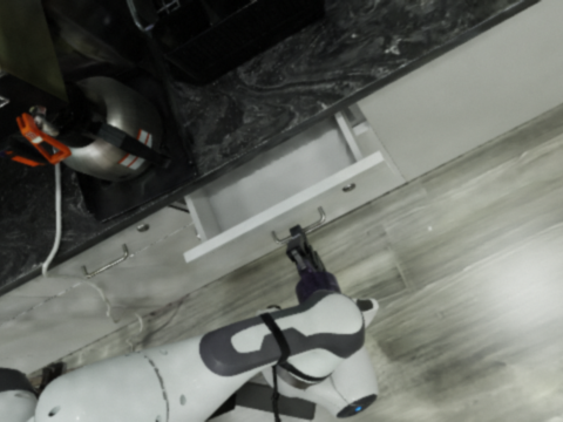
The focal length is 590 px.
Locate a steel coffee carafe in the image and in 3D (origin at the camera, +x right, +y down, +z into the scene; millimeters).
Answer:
[126, 123], at (-247, -139, 951)

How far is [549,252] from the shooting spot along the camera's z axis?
1.576 metres

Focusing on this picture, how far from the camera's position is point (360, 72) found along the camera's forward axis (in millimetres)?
957

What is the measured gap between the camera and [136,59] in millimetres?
1047

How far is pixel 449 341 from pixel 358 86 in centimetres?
94.7

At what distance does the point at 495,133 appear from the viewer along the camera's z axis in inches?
61.72

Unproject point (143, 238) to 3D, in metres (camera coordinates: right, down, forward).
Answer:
(-0.280, 0.056, 1.217)

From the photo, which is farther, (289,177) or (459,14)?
(289,177)

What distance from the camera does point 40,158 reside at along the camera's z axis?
0.787 m

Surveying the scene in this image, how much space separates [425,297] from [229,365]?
43.39 inches

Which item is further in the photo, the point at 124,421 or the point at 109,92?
the point at 109,92

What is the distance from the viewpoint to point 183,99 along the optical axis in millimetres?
1059

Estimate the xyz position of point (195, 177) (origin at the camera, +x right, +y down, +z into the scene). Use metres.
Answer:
(-0.147, -0.057, 1.016)

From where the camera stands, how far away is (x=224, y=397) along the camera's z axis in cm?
69.1

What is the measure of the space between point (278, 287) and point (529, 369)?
0.749 meters

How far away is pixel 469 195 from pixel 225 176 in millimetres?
805

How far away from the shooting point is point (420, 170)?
1612mm
